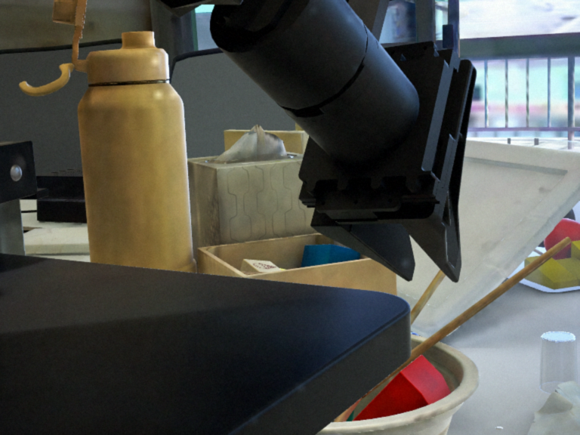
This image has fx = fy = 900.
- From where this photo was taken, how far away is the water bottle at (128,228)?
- Around 749mm
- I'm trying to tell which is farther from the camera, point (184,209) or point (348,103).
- Point (184,209)
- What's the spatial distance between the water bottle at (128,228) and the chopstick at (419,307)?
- Around 304mm
